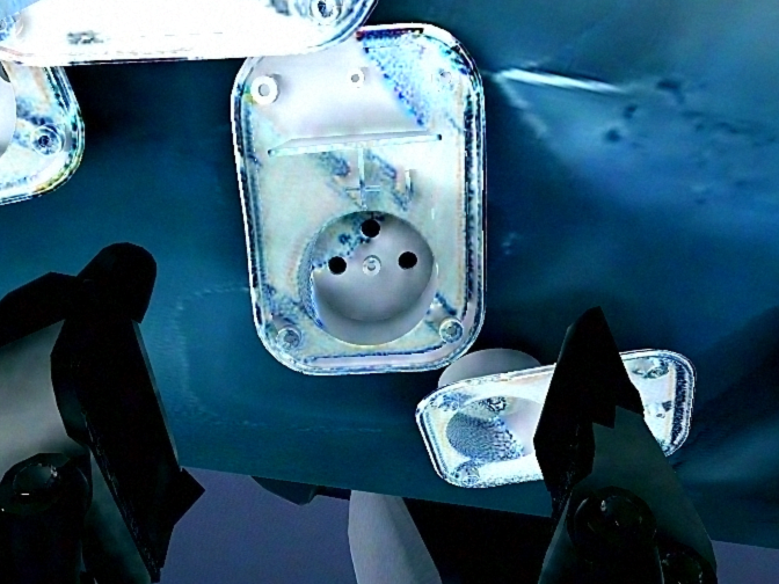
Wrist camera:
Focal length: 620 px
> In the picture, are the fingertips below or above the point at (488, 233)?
below
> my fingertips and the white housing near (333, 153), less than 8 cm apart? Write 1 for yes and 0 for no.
1
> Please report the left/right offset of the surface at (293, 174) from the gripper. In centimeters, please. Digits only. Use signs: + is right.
-1.7
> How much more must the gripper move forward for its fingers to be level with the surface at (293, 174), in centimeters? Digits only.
3.2
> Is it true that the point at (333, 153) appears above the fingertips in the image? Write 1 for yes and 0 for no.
1
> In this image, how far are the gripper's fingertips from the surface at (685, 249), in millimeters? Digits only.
103
